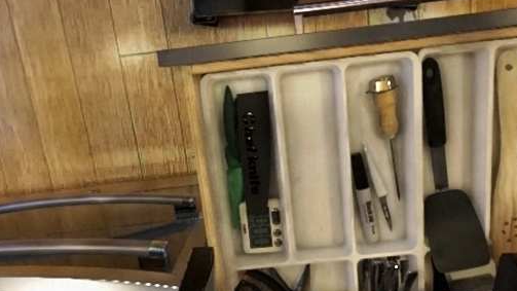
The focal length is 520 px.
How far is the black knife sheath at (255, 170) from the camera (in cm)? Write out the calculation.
True size ≈ 17.3 cm
Opposite edges: (252, 92), (258, 214)
Size in the image = √((258 − 252)² + (214 − 92)²) = 122 px
Distance from the camera = focal length × true size / size in the image = 520 × 17.3 / 122 = 73.7 cm
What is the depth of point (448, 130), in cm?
74.5
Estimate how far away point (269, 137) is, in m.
0.739
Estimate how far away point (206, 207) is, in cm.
69.6
